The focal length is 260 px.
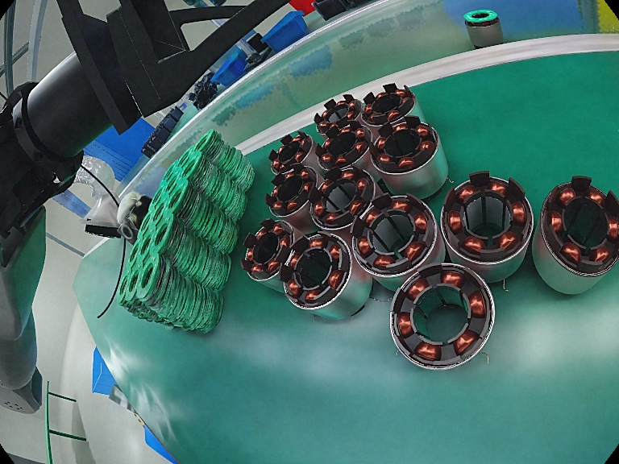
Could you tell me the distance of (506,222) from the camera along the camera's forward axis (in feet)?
0.33

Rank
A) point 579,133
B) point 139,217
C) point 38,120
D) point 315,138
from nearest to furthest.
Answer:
1. point 38,120
2. point 579,133
3. point 315,138
4. point 139,217

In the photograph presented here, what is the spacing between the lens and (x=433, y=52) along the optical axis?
256 mm

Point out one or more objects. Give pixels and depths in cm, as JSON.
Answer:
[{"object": "bare stator", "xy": [371, 251], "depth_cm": 12.6}, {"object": "copper wound silver stator", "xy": [558, 255], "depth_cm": 6.8}]

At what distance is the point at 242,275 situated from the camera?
0.761 ft

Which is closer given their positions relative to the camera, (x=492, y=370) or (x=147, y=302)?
(x=492, y=370)

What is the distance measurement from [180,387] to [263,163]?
278mm

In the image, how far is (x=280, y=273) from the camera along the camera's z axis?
14.4 cm

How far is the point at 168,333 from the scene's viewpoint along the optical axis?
0.27m

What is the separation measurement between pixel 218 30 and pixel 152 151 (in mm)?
1336

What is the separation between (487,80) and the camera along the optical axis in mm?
164

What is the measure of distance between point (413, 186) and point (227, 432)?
22.6 centimetres

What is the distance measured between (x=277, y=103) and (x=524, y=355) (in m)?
0.50

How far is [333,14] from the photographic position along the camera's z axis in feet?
1.77

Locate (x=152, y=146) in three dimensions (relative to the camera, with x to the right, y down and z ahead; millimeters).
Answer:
(-763, -418, 1051)

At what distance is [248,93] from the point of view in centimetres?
61.8

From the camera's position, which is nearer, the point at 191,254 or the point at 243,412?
the point at 243,412

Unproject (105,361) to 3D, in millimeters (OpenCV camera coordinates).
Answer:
(-443, 281, 389)
